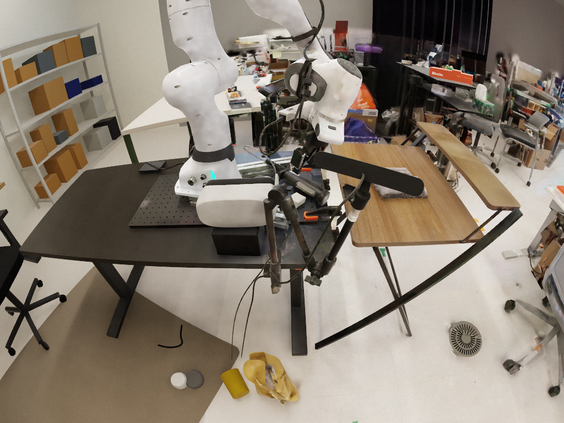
1. Which object has the greater depth, the point at (218, 278) or the headset at pixel (228, 208)?
The point at (218, 278).
2. How far off is the yellow bag at pixel (254, 369) from the office chair at pixel (554, 288)? Round it.
55 in.
3. the depth at the point at (321, 264)? Round it.
21 in.
